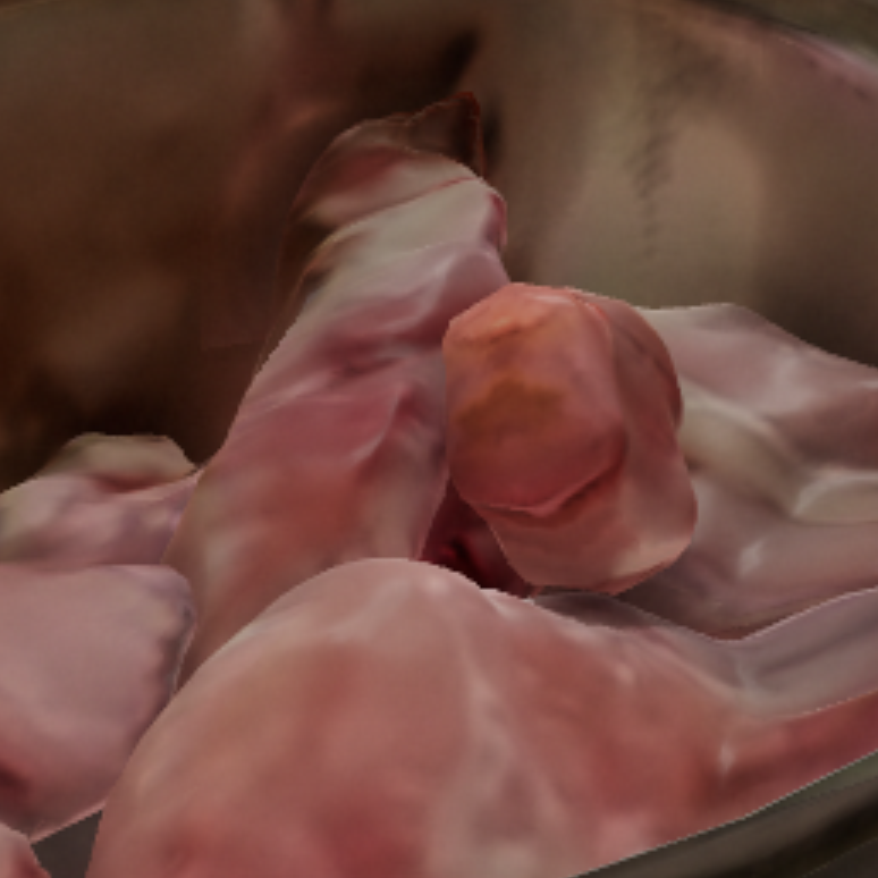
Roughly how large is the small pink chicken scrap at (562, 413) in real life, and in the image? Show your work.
True span ≈ 2.9 cm
Endpoints: (545, 286), (586, 588)
Apparent span = √((586 − 545)² + (588 − 286)²) = 305 px
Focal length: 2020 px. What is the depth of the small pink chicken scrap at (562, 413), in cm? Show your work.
Distance = focal length × true span / apparent span = 2020 × 2.9 / 305 = 19.2 cm
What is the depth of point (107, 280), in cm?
26.0
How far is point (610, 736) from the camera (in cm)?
17.4
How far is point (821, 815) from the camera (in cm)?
12.0
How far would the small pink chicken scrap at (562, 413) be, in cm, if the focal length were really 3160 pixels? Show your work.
Distance = focal length × true span / apparent span = 3160 × 2.9 / 305 = 30.0 cm
